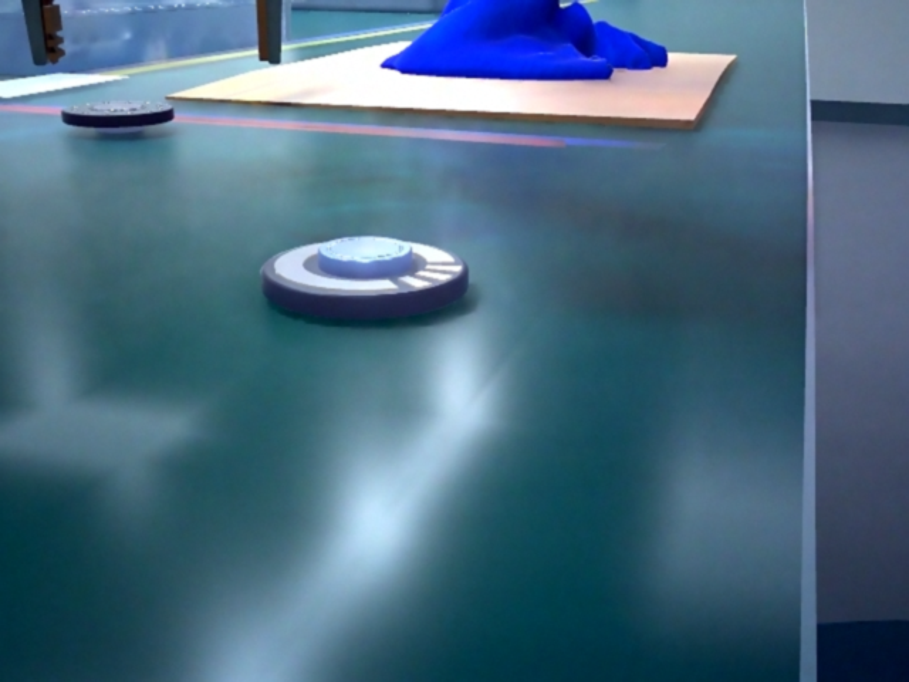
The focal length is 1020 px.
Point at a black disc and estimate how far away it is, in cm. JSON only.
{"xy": [101, 115], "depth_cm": 38.0}
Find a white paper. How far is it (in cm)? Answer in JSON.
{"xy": [41, 87], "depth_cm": 51.1}
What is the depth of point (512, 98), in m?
0.480
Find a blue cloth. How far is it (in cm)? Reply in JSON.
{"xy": [531, 33], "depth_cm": 56.6}
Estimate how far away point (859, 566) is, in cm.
152.8
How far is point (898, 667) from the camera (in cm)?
87.2
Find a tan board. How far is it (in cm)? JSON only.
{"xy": [658, 98], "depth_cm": 48.0}
